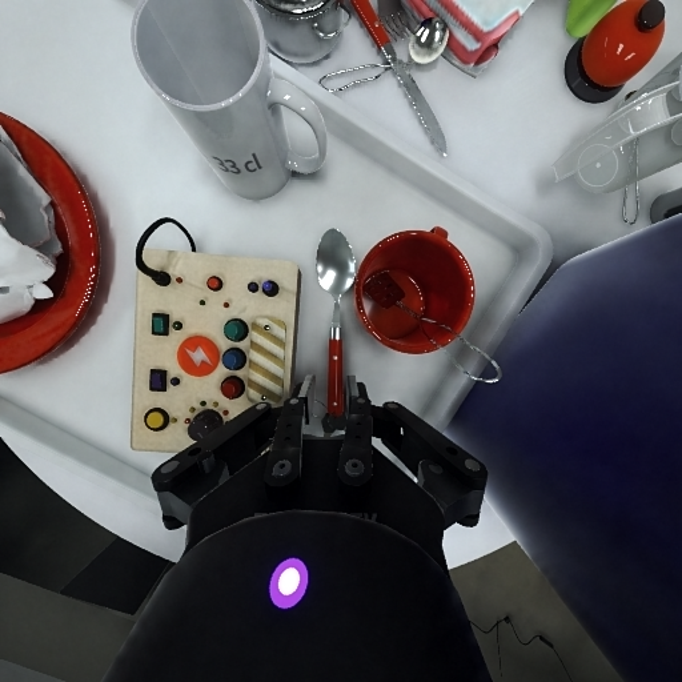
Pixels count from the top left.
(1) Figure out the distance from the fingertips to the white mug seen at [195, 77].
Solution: 27.1 cm
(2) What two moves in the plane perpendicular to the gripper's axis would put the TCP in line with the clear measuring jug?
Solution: right by 23.9 cm, up by 19.5 cm
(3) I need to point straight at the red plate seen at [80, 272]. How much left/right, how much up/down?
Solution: left by 24.7 cm, up by 9.1 cm
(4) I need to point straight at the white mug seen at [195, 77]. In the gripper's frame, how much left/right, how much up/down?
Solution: left by 10.9 cm, up by 24.1 cm
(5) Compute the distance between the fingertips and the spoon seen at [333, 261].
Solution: 12.8 cm
